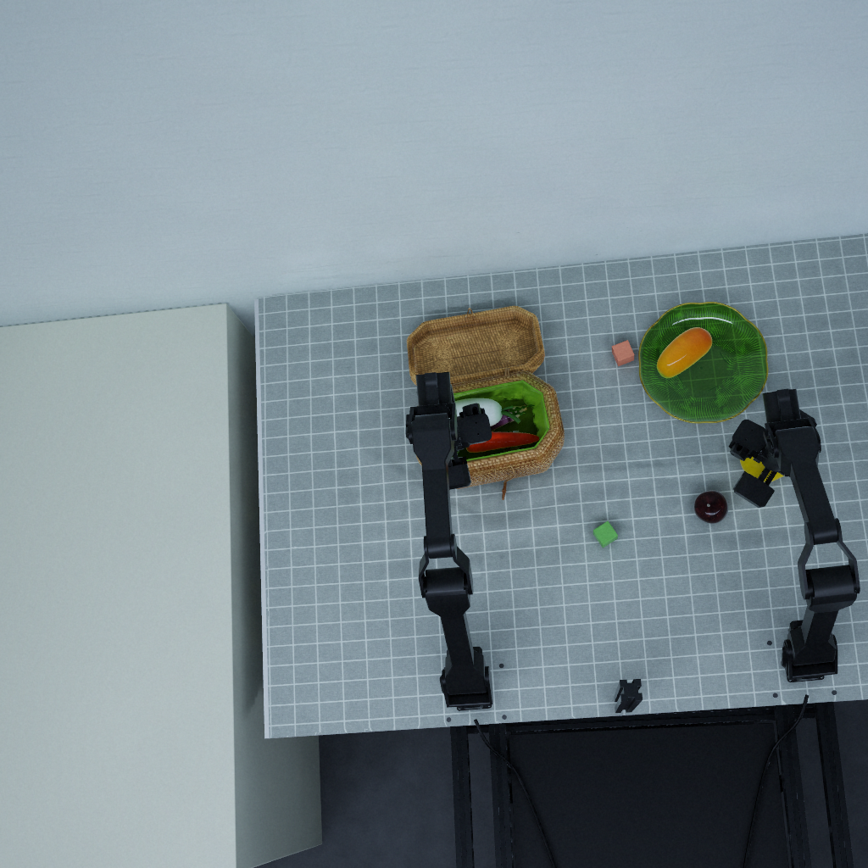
1. The dark purple fruit @ [706, 510] — how wide is it in reality?
0.2 ft.
